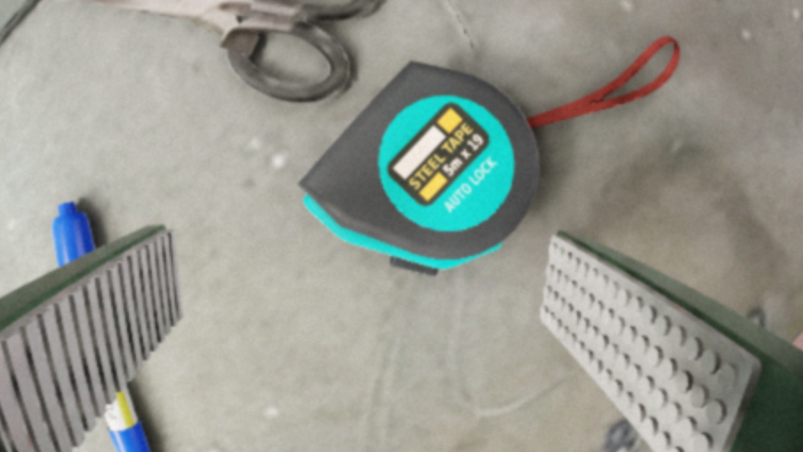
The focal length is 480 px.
Looking down the gripper's axis, the fingertips are behind the tape measure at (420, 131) by 0.05 meters.
Comparing distances from the fingertips to the spot at (339, 67) and to the scissors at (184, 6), the shorter one belongs to the spot at (339, 67).
The left-right offset of the tape measure with respect to the end effector is 0.02 meters to the right.
In the tool frame, the up-or-down offset from the tool line to the tape measure is 0.03 meters up.
The spot at (189, 2) lies ahead of the gripper tips, along the gripper axis, by 0.10 meters.
